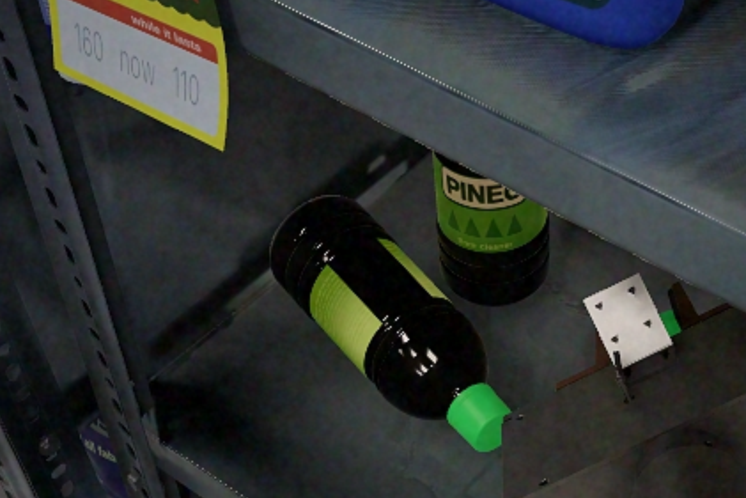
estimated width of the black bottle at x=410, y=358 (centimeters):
6
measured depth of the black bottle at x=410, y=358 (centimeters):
89
